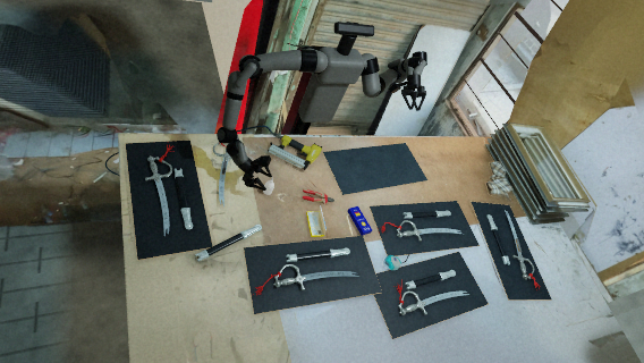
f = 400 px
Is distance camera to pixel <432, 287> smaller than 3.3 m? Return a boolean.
True

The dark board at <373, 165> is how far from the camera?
2.01 m

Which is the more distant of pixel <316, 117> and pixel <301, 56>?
Pixel <316, 117>

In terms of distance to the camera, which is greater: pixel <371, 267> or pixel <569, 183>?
Pixel <569, 183>

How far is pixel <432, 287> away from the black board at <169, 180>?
1.18 m

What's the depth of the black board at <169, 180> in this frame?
1.60 m

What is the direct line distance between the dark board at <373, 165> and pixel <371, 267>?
0.57 m

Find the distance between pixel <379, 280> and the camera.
1.64 m

